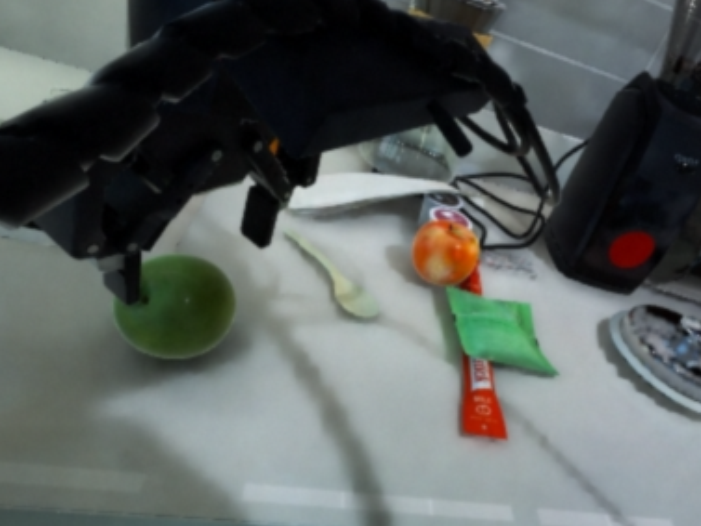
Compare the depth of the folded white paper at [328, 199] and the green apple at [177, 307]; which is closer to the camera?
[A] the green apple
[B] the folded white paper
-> [A] the green apple
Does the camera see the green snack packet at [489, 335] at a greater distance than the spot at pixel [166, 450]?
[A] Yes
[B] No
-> [A] Yes
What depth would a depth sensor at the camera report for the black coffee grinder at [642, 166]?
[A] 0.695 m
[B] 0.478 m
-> [B] 0.478 m
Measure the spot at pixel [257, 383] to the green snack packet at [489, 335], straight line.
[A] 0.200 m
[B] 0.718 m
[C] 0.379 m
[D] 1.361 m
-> [A] 0.200 m
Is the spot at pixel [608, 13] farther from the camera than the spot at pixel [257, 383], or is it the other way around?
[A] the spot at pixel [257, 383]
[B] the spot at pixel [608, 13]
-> [B] the spot at pixel [608, 13]
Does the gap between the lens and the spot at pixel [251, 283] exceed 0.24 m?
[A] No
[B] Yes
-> [B] Yes
